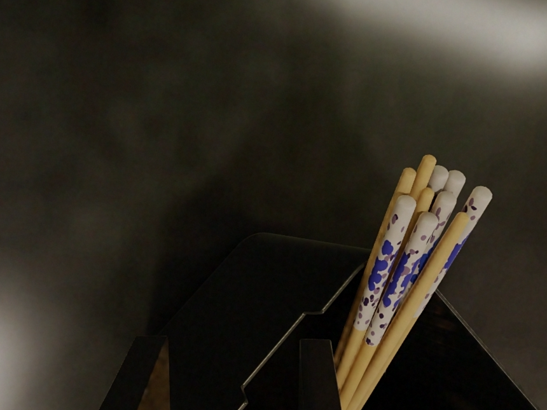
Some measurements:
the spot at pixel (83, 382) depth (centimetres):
35
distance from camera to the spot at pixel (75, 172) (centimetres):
34
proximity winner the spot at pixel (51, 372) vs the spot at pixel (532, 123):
spot at pixel (51, 372)
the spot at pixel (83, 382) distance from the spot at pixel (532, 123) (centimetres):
31
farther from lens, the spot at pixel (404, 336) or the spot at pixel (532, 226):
spot at pixel (532, 226)
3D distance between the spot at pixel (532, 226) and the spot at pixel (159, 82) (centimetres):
26
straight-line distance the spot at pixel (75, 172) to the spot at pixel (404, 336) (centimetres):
17
